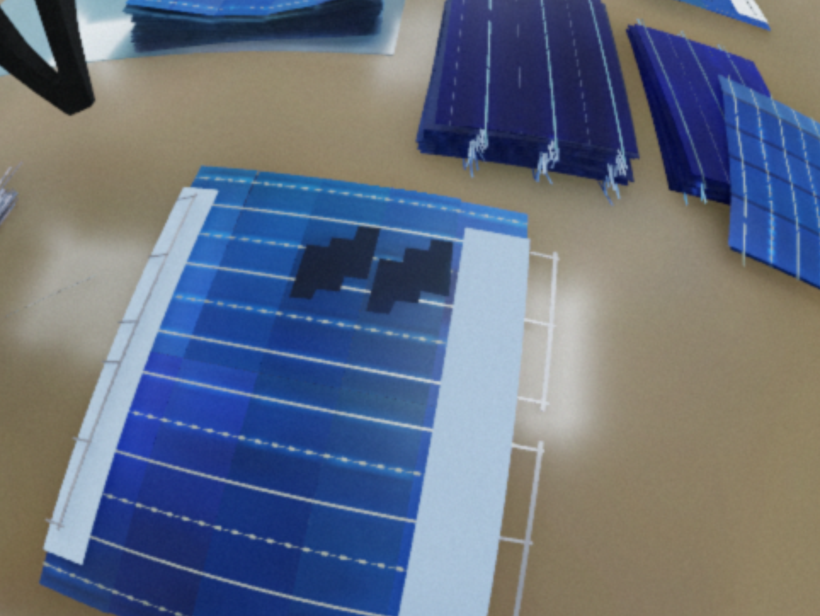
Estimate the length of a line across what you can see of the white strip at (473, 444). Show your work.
Real size ≈ 3.1 cm
Edges: (430, 437), (510, 451)
Size in pixels = √((510 − 430)² + (451 − 437)²) = 81 px
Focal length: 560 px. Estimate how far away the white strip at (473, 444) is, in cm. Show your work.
Depth = focal length × real size ÷ size in pixels = 560 × 3.1 ÷ 81 = 21.4 cm
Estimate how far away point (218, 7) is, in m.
0.32
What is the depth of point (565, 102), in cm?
27.1
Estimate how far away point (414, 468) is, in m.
0.21
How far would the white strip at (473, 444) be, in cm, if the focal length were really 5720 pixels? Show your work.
Depth = focal length × real size ÷ size in pixels = 5720 × 3.1 ÷ 81 = 218.9 cm
